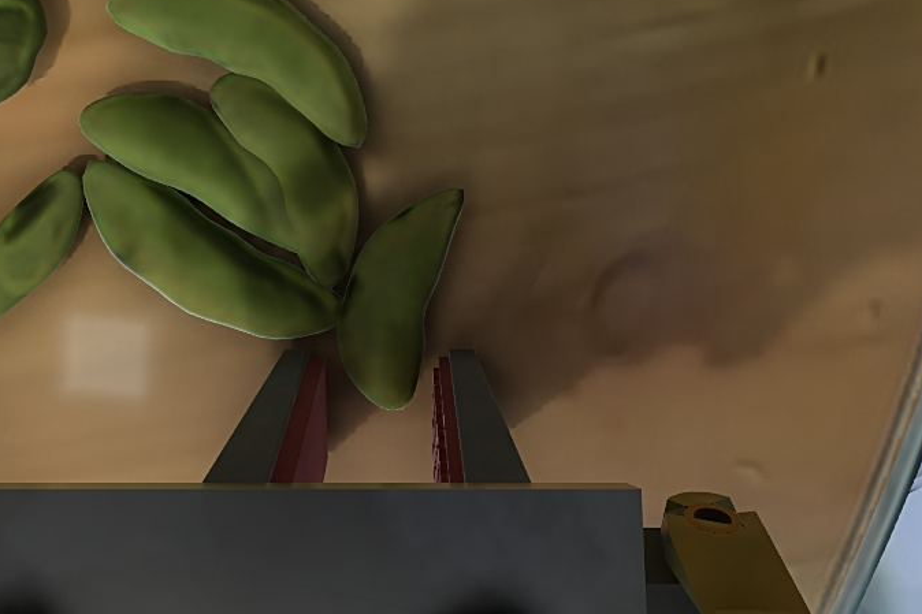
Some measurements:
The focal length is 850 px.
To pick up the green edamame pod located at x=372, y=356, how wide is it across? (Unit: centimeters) 1.5 centimeters or so.
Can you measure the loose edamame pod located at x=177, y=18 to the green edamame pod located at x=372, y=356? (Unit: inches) Roughly 2.6 inches in a straight line.
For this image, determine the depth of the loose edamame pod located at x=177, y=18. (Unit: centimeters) Around 13.5 centimeters.
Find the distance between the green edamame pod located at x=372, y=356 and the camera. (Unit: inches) That's 5.9 inches.
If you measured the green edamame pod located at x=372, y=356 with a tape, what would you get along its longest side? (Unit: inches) My estimate is 1.4 inches.
